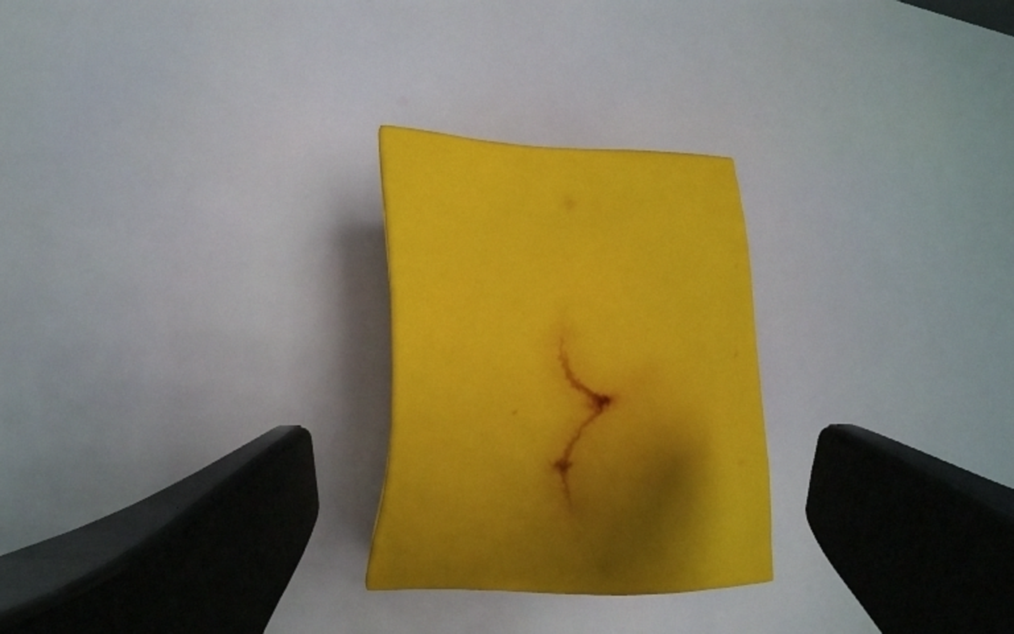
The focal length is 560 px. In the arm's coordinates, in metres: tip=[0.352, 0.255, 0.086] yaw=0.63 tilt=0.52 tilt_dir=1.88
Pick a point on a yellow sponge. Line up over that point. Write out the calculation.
Yellow sponge: pixel (544, 455)
Going straight down, the gripper lands at: (535, 462)
Offset right in the image: about 0.003 m
Offset up in the image: about 0.002 m
Image right, in the arm's axes = (cos(yaw), sin(yaw)) = (cos(0.63), sin(0.63)) = (0.808, 0.589)
Image up, in the arm's axes = (-sin(yaw), cos(yaw)) = (-0.589, 0.808)
Move = offset right * image right + offset up * image up = 0.003 * (0.808, 0.589) + 0.002 * (-0.589, 0.808) = (0.001, 0.003) m
Goal = tip + move = (0.352, 0.255) + (0.001, 0.003) = (0.353, 0.258) m
Length of the move = sqrt(0.001^2 + 0.003^2) = 0.003 m
Lined up already (within 0.02 m)? 0.003 < 0.02, so yes
